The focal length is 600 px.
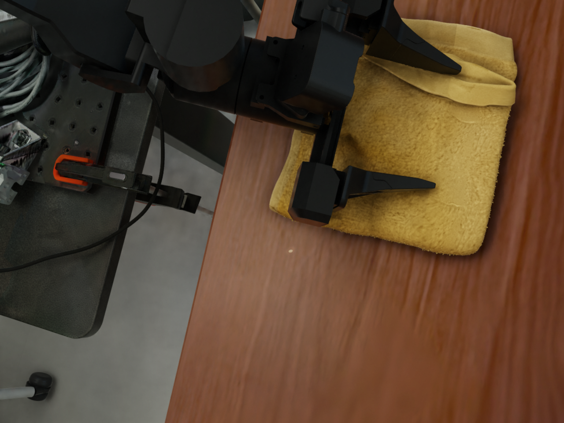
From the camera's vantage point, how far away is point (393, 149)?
0.46 m

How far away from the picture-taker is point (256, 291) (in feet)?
1.64

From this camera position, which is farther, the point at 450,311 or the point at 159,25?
the point at 450,311

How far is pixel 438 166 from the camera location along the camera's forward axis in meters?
0.45

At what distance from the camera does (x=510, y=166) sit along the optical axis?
0.46m

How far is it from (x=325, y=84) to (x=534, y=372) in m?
0.26

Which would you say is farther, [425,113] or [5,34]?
[5,34]

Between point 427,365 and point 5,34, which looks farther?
point 5,34

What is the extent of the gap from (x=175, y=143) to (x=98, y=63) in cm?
48.1

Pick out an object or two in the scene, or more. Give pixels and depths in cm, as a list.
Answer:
- grey cable (8, 90): 61.3 cm

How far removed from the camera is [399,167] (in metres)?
0.46

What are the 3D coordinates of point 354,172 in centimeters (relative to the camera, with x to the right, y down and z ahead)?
(5.0, -2.7, 41.5)

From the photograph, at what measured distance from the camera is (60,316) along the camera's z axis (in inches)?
23.46

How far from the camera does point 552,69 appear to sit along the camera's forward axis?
46.4 cm

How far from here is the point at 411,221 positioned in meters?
0.45

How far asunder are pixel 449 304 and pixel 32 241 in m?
0.42

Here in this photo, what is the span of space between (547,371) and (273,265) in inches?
8.76

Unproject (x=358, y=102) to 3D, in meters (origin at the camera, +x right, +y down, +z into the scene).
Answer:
(0.060, -0.085, 0.465)
